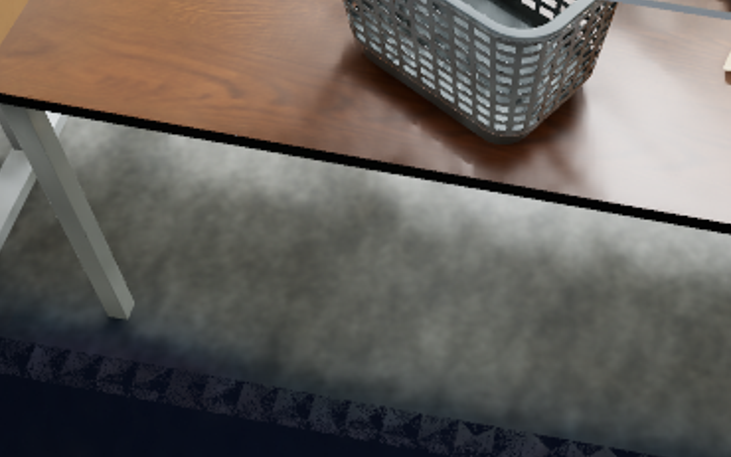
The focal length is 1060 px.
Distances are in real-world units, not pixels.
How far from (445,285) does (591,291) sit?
0.32 m

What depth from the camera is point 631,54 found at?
1.66 metres

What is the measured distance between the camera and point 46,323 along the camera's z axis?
2305 mm

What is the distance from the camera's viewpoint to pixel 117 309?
2.27m

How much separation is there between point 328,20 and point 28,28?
0.48 m

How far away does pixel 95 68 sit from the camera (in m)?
1.70

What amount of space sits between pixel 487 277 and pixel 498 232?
0.412 ft

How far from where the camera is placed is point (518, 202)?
2.42 meters

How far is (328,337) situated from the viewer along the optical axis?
7.364ft

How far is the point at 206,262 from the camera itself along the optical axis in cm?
237.2

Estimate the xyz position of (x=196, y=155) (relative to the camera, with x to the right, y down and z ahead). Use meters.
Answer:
(-0.394, -0.171, 2.549)

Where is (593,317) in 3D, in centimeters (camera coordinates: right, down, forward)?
(49.1, 19.1, 223.4)

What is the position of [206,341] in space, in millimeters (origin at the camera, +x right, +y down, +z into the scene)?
(-332, 238, 2257)

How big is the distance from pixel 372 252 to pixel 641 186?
94.2 cm

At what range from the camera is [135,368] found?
222.9 centimetres

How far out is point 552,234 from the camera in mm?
2364
